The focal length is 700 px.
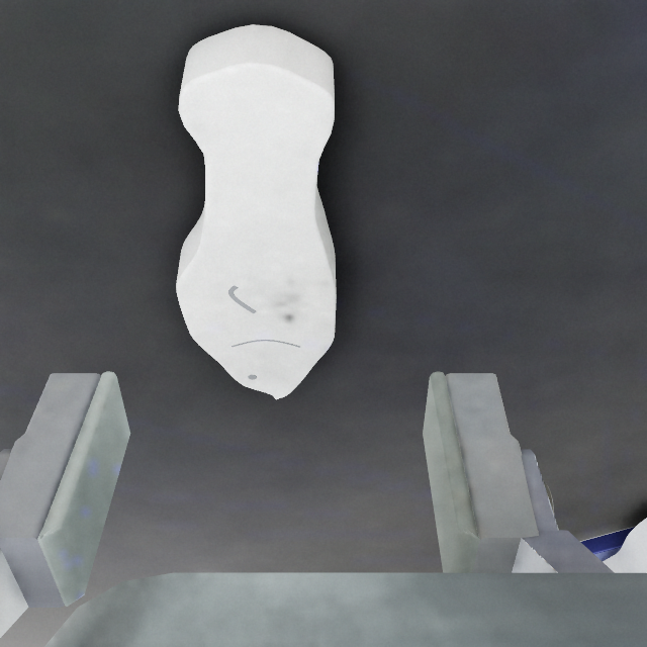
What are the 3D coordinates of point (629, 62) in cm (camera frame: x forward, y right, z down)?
(12.3, 5.3, -4.6)

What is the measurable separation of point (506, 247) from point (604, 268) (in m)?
0.026

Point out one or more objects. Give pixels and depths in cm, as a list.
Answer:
- white fish [273,305]: 15.6 cm

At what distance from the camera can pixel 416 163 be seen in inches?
5.53

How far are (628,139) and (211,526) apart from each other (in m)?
0.225

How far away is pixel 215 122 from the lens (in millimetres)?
117

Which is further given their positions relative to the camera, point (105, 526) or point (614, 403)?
point (105, 526)

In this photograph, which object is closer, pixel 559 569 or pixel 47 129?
pixel 559 569

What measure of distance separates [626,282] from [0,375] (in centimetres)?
17.0

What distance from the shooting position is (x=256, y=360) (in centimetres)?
17.3

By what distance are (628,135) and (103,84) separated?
98 mm

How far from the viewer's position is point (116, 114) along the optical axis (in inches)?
5.13

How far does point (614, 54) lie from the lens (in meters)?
0.122

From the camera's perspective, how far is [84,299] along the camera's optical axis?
173mm

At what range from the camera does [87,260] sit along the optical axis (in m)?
0.162

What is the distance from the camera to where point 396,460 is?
0.247 metres

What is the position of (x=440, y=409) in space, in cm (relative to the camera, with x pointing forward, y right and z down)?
(12.1, 2.0, 1.5)

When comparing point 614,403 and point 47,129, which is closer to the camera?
point 47,129
